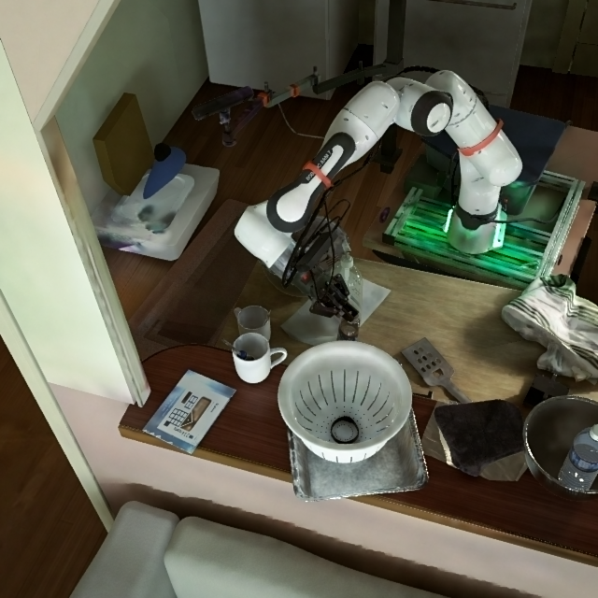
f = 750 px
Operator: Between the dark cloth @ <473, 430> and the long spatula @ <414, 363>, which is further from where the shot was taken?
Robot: the long spatula
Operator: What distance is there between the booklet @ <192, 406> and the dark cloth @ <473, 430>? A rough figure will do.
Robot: around 62 cm
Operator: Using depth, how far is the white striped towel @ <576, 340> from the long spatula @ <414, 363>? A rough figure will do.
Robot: around 42 cm
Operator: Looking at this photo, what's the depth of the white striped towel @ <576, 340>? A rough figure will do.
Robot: around 192 cm
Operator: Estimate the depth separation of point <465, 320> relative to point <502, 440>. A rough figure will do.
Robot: around 45 cm
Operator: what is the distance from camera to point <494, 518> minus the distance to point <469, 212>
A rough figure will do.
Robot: around -64 cm
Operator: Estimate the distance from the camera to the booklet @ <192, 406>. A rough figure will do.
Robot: around 167 cm
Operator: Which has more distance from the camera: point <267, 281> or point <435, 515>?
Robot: point <267, 281>
